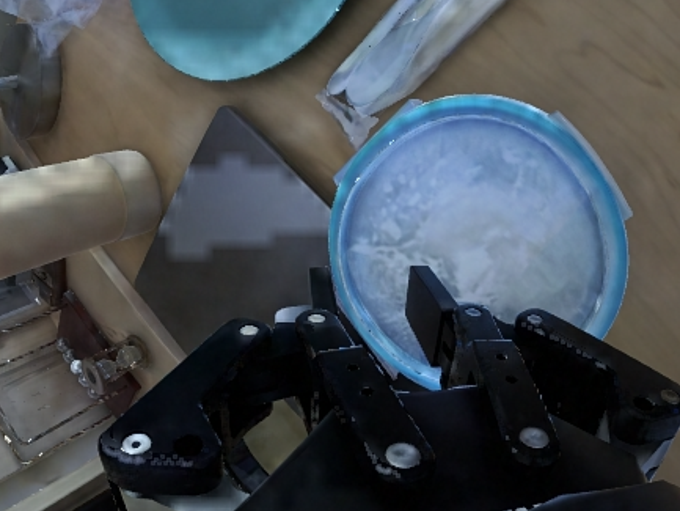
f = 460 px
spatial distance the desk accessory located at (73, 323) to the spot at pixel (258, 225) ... 39.3 cm
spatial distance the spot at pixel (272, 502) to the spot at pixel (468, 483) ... 3.4 cm
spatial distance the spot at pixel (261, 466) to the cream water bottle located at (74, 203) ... 29.7 cm
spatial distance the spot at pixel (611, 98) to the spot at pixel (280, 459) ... 39.7 cm
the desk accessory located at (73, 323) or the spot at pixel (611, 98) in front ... the spot at pixel (611, 98)
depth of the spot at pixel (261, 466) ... 39.7 cm
